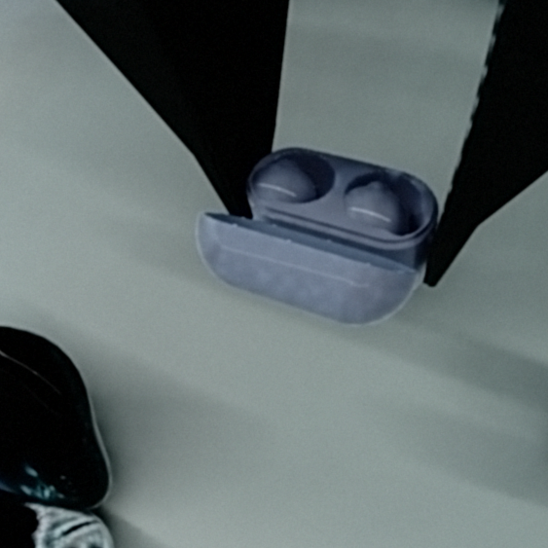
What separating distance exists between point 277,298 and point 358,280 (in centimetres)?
1.7

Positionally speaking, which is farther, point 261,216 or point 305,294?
point 261,216

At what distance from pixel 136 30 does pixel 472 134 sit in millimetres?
56

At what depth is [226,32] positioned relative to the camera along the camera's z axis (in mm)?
87

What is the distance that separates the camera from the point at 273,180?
106 mm

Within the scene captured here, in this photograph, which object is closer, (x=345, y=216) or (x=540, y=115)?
(x=540, y=115)

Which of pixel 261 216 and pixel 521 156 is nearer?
pixel 521 156

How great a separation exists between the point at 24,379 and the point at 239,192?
0.228 feet

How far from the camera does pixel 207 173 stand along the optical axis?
0.340ft

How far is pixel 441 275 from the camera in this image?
0.100 meters

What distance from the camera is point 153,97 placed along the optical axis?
86 mm

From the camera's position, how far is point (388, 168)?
0.105 m

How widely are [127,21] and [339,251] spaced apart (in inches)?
2.41

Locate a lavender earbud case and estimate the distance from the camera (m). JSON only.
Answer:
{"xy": [345, 251], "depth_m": 0.100}

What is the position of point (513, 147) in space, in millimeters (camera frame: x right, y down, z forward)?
(34, -18, 61)

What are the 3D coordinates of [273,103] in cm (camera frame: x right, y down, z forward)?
(0.0, -4.2, 11.4)

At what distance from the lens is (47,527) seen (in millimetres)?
105

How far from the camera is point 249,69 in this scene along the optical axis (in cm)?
9.9
